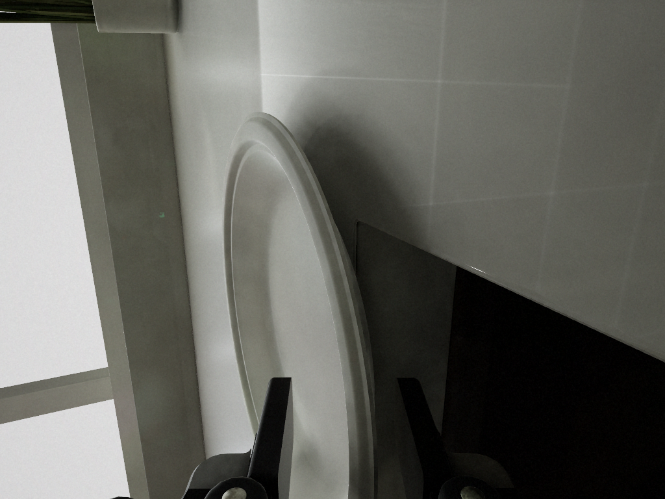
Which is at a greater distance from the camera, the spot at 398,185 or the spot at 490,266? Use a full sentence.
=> Of the spot at 398,185 and the spot at 490,266, the one with the larger depth is the spot at 398,185.
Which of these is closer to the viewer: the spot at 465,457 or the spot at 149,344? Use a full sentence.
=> Measured from the camera, the closer of the spot at 465,457 and the spot at 149,344 is the spot at 465,457.
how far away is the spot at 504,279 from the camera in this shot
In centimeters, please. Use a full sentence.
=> Seen from the camera, the spot at 504,279 lies at a depth of 7cm.
